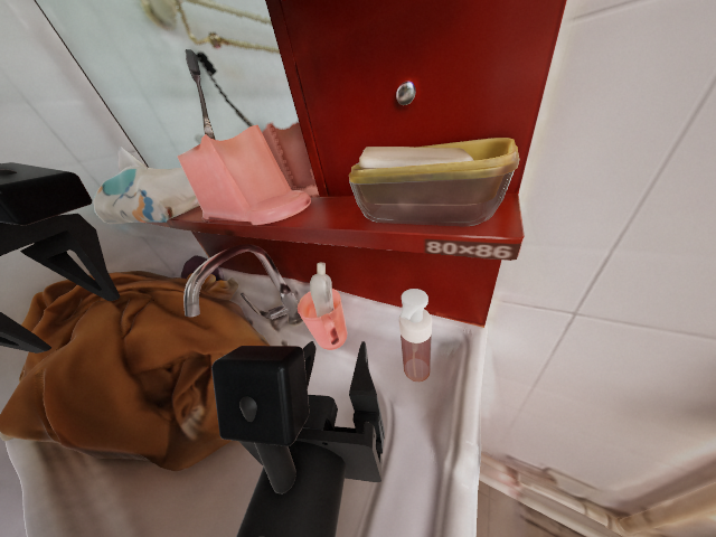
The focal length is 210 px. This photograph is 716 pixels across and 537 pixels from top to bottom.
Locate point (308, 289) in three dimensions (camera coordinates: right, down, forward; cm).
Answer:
(-11.7, 4.9, 50.3)

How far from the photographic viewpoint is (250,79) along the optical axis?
0.928 ft

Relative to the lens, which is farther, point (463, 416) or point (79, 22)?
point (79, 22)

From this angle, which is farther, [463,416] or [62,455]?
[62,455]

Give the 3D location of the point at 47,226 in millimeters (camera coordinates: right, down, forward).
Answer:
(-258, -35, 178)

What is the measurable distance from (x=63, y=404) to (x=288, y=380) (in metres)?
0.459

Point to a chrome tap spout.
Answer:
(188, 302)

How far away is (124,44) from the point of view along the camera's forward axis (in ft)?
1.132

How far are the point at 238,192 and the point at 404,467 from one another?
1.351 ft

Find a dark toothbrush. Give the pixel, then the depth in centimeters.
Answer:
(196,72), 29.7 centimeters

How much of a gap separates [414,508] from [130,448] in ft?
1.420

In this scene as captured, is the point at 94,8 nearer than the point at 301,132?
No

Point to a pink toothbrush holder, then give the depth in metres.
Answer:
(232, 171), 0.293 metres

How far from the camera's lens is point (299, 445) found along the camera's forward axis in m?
0.141

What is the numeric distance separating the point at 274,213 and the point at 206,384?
0.363 metres

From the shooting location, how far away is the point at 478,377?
293mm

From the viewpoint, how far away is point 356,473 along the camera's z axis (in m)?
0.160

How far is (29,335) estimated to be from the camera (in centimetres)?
16.8

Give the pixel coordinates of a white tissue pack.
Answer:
[132,205]

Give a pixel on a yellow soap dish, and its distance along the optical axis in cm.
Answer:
(501, 152), 19.5 cm

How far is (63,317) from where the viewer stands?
391mm

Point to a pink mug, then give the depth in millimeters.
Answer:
(332,326), 350 millimeters

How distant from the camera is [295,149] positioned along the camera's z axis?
312mm
